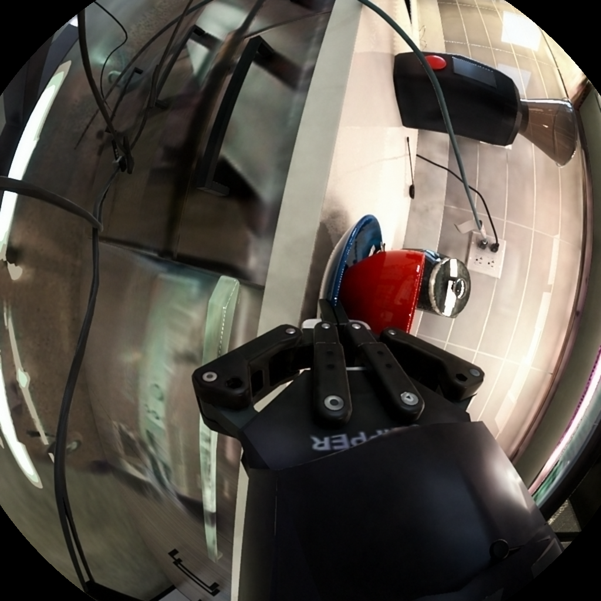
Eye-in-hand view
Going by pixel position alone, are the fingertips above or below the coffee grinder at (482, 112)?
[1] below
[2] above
[1] below
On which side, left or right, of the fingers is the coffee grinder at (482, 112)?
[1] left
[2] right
[2] right
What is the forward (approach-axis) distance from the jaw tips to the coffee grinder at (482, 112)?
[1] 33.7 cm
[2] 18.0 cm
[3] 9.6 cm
[2] 18.0 cm
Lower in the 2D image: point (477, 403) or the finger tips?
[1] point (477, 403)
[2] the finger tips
[1] point (477, 403)
